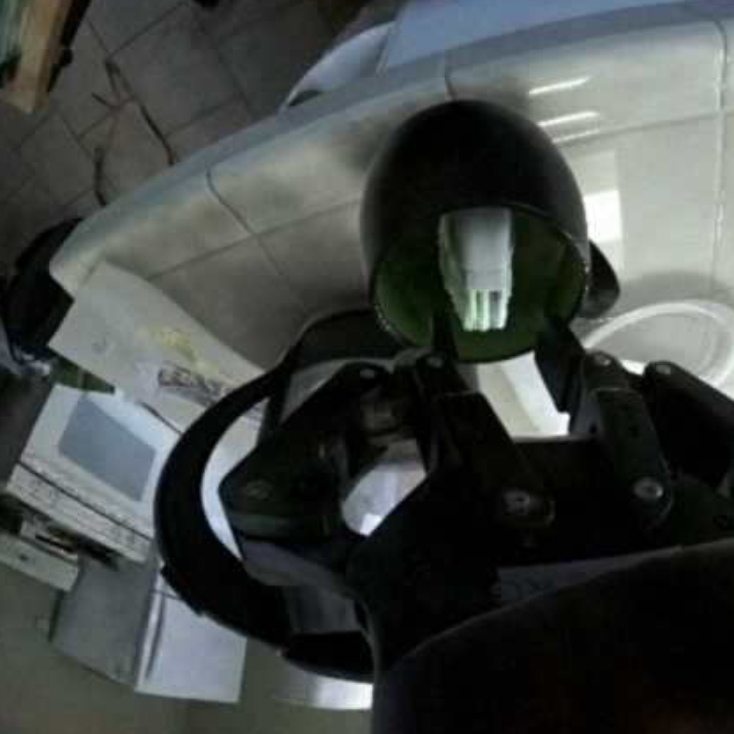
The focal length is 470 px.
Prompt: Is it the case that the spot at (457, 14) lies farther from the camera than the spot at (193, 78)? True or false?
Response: False

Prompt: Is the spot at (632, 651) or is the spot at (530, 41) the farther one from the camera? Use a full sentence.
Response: Looking at the spot at (632, 651) and the spot at (530, 41), the one further back is the spot at (530, 41).

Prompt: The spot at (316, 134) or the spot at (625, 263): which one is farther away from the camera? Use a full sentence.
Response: In terms of distance to the camera, between the spot at (316, 134) and the spot at (625, 263) the larger belongs to the spot at (625, 263).

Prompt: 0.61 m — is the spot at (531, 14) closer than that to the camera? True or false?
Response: True

